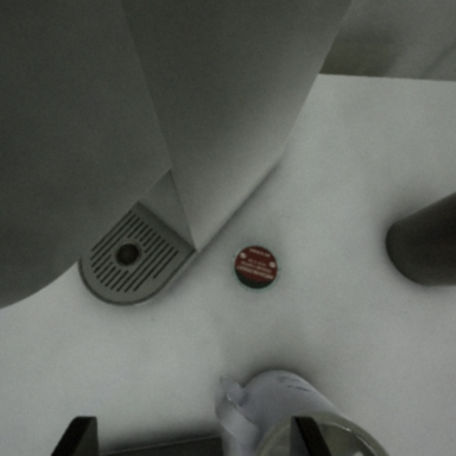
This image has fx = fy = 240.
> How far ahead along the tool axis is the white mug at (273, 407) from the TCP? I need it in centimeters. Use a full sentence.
The fingertips would come level with the white mug at (273, 407) after a forward move of 7.2 cm.
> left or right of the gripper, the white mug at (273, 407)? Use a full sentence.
In this image, the white mug at (273, 407) sits on the gripper's right.
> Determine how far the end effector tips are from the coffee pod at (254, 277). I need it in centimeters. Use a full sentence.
The gap between the jaw tips and the coffee pod at (254, 277) is about 14.8 cm.
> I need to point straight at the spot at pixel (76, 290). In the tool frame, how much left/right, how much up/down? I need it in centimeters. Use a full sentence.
In the gripper's frame, pointing the fingers straight at the spot at pixel (76, 290) calls for a shift of 14.5 cm left and 2.2 cm down.
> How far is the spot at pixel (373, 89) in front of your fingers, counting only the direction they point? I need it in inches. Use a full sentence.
The forward distance from the fingertips along the gripper's pointing direction to the spot at pixel (373, 89) is 11.2 in.
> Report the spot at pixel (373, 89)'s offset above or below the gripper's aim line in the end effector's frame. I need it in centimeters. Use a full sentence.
In gripper coordinates, the vertical correction needed to align with the spot at pixel (373, 89) is 23.5 cm up.
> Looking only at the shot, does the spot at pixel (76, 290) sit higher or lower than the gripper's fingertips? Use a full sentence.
The spot at pixel (76, 290) is higher in the shot.
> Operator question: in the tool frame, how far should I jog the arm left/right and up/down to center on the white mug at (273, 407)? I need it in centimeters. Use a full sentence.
Aligning the claw with the white mug at (273, 407) in the gripper's frame takes 5.2 cm right and 6.5 cm down.
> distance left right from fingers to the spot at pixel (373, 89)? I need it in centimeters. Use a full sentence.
The lateral shift required before the jaws line up with the spot at pixel (373, 89) is 24.2 cm right.
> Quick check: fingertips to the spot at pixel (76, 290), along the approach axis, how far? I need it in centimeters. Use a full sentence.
The spot at pixel (76, 290) lies ahead of the gripper tips, along the gripper axis, by 18.3 cm.
